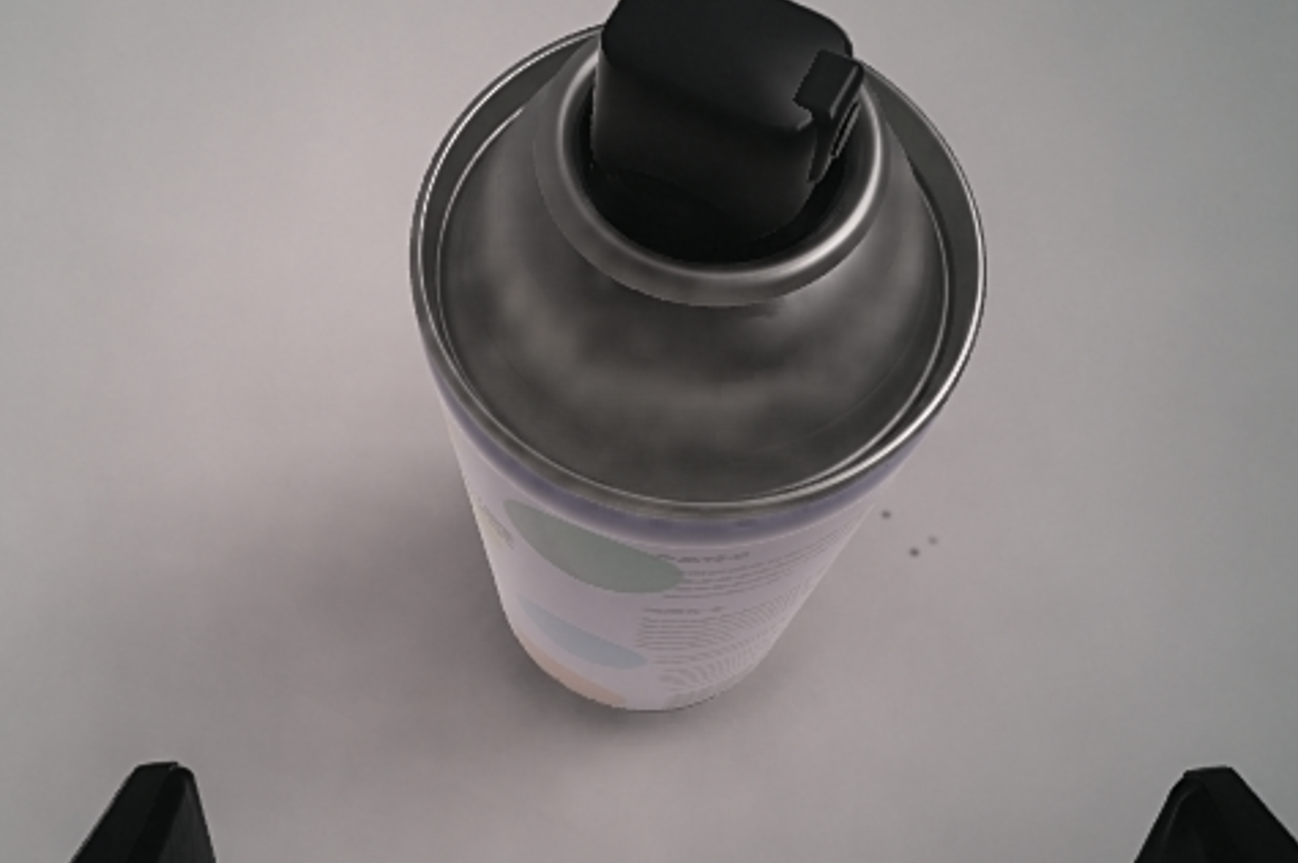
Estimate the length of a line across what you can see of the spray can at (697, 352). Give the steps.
Actual size ≈ 5.9 cm
Endpoints: (431, 158), (885, 489)
Size in the image = sqrt((885 - 431)^2 + (489 - 158)^2) = 562 px
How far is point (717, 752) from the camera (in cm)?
22.9
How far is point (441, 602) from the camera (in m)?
0.241
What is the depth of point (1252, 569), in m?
0.242
